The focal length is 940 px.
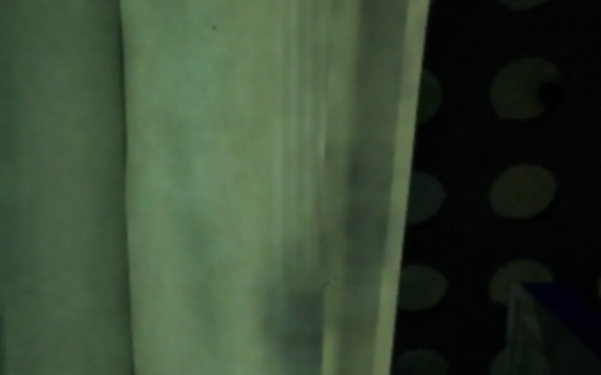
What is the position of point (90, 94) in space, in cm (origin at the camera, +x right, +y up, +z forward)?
(-3.6, 1.6, 16.1)

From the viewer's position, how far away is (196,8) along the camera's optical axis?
0.135 meters

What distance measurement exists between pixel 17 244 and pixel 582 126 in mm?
110

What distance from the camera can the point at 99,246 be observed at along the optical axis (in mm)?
174

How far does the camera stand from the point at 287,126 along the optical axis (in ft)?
0.411

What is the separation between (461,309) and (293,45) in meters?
0.101

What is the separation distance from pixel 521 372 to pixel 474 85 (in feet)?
0.231

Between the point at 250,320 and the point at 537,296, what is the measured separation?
49 mm

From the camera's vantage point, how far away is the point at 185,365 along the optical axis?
0.171 metres

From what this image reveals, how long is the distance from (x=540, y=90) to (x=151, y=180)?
1.701ft

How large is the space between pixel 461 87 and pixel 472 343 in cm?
6.0

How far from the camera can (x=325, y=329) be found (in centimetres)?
14.1

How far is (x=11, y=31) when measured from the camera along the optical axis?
0.156 meters

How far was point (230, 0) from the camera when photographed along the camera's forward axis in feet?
0.420

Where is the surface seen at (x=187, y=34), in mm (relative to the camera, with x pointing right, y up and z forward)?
(-17, 23, 139)

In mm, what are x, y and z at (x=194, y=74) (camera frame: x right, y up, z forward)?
(-16, 17, 141)

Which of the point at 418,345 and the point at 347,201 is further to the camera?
the point at 418,345

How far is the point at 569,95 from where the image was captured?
0.180m

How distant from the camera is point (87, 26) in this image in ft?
0.510
